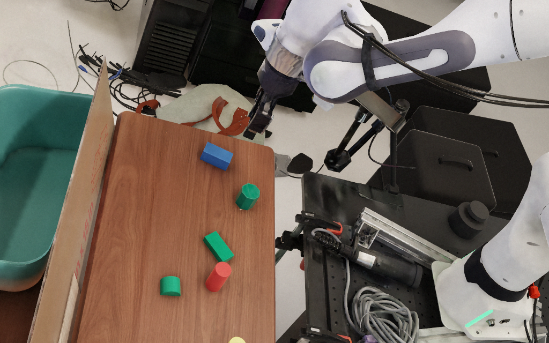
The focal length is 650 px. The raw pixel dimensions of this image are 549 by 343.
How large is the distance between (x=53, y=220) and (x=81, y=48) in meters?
1.29

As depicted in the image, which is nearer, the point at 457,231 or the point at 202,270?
the point at 202,270

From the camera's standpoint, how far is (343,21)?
1000mm

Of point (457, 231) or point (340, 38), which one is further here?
point (457, 231)

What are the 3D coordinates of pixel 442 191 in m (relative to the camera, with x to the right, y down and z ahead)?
(0.458, 0.054, 1.774)

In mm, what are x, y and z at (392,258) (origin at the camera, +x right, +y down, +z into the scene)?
(250, 185, 1373)

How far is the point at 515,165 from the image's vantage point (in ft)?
8.46

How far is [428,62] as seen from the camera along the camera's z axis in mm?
921

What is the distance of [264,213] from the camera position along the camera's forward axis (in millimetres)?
1329

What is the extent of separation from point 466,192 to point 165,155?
902 millimetres

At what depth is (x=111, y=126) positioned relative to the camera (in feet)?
4.32

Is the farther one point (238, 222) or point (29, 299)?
point (238, 222)

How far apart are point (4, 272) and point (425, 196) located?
1.13m

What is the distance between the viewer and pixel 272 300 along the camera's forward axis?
1.21 metres

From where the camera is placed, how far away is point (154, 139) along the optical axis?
1.34m

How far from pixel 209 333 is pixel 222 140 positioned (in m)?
0.45

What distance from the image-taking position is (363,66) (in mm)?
949
